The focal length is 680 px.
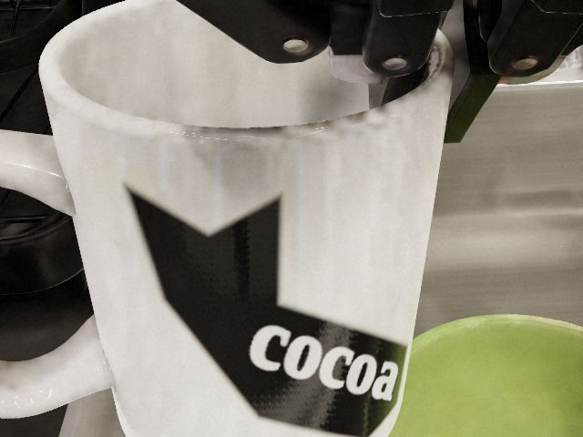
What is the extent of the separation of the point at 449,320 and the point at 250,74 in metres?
0.322

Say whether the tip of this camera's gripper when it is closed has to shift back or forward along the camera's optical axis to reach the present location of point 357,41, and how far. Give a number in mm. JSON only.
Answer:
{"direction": "back", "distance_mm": 42}

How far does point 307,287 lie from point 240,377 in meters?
0.027

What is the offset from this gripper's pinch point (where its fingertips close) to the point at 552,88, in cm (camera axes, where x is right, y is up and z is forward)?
(15.0, 6.2, 29.9)

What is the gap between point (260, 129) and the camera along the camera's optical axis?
111mm

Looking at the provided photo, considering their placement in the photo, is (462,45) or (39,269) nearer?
(462,45)

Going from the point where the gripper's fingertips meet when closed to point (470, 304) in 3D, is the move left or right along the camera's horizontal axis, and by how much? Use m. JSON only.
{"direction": "right", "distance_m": 0.097}

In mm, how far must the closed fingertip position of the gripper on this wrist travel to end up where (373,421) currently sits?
80

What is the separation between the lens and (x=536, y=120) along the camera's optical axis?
478mm

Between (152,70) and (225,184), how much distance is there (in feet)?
0.250

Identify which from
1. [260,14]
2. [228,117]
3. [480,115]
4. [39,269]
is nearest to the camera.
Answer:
[260,14]

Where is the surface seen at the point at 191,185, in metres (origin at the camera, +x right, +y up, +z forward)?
(-0.017, 0.006, 0.116)

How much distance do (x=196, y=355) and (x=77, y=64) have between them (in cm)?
7.0

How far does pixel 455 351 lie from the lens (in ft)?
1.121

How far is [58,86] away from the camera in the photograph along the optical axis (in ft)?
0.409

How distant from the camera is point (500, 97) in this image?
469 mm

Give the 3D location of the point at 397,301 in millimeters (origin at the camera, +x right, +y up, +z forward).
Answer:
(24, -19, 150)

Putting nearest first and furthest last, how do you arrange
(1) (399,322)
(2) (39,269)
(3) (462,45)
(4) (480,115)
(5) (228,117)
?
1. (3) (462,45)
2. (1) (399,322)
3. (5) (228,117)
4. (2) (39,269)
5. (4) (480,115)

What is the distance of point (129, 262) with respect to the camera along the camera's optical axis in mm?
133

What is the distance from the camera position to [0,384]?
16.9cm

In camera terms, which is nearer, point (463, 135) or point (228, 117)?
point (463, 135)

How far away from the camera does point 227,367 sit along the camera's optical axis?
14.1 centimetres

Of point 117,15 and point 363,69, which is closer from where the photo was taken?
point 363,69

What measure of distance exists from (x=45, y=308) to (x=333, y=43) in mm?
215

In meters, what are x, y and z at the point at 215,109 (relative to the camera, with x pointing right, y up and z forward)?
(-0.022, 0.031, 0.195)

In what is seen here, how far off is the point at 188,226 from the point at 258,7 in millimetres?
40

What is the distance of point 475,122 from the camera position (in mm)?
478
